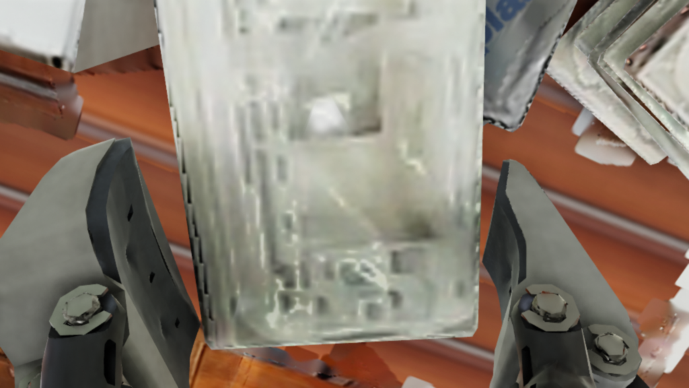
### Range to the point at 186,164? No need to be exact.
It's roughly 12cm from the lens.

### Camera-to-point at 660,8 range? No need to be exact.
About 16cm from the camera.

### From where this photo was taken, how far away is the point at 43,23? No need to be exact.
Roughly 14cm from the viewpoint.

### What's the range from the camera to the point at 549,273? No need to be exact.
It's 10cm away.

### So how far away from us is the point at 321,48 in this picture? No need to be exact.
Its depth is about 11cm.

### How far off is the point at 306,246 from whoever took this picture? No need to be exact.
Looks like 13cm.

